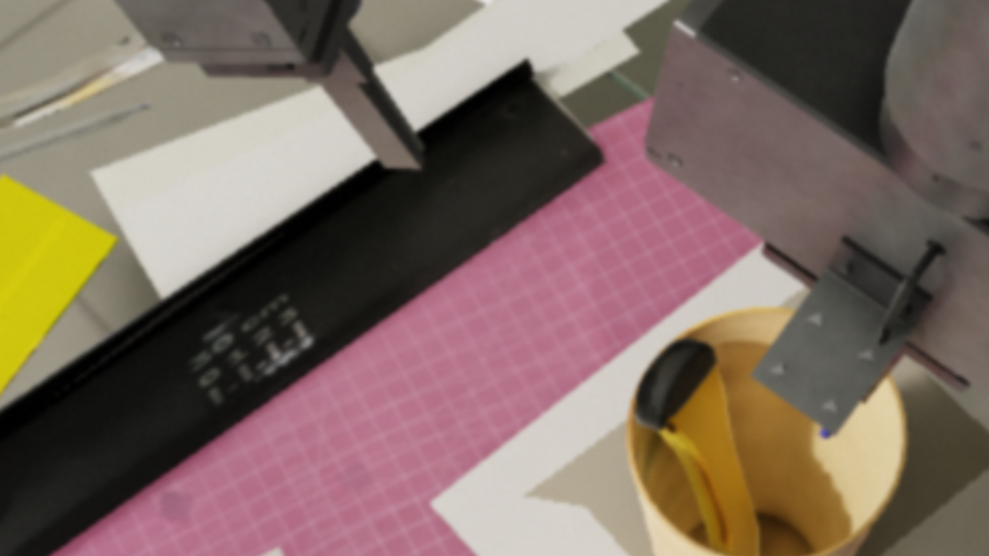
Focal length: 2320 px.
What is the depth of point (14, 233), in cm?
95.9
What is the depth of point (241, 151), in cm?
96.9
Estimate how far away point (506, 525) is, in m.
0.890
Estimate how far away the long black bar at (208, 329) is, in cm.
94.1
